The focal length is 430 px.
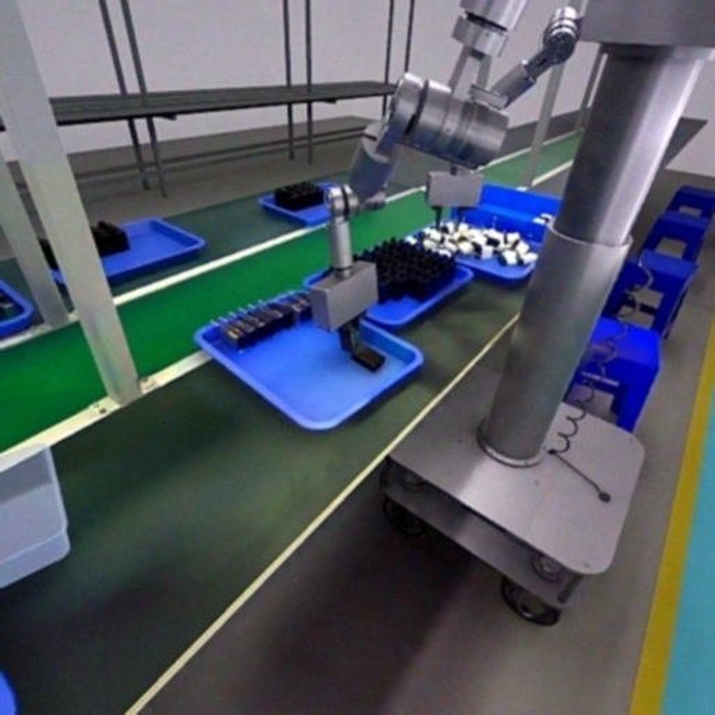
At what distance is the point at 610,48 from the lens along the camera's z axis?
66.4cm

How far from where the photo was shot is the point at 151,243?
1326 mm

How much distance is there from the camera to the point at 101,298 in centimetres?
65.6

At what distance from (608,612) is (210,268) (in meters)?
1.513

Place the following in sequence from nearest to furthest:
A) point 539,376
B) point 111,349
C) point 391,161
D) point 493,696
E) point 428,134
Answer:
1. point 428,134
2. point 391,161
3. point 111,349
4. point 539,376
5. point 493,696

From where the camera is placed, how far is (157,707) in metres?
1.032

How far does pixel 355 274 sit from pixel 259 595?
0.989m

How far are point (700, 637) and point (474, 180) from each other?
143.0 centimetres

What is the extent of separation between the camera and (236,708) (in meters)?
1.037

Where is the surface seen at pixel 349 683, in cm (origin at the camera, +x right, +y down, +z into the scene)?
(-1.9, 82.2, 108.7)

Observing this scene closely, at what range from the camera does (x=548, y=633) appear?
1.201 meters

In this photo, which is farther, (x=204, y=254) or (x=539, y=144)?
(x=539, y=144)

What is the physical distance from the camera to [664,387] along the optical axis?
211.0cm

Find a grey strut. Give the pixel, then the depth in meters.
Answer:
[111,351], 0.703 meters

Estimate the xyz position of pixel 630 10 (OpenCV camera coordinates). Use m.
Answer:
(0.365, -0.464, 0.577)

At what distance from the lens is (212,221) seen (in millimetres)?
1511

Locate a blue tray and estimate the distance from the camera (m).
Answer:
[286,374], 0.848 m

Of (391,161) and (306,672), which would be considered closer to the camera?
(391,161)

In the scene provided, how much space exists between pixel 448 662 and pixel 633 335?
4.255 ft

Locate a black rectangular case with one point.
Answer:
(363, 352)

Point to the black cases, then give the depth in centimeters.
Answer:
(291, 196), 158.3 centimeters
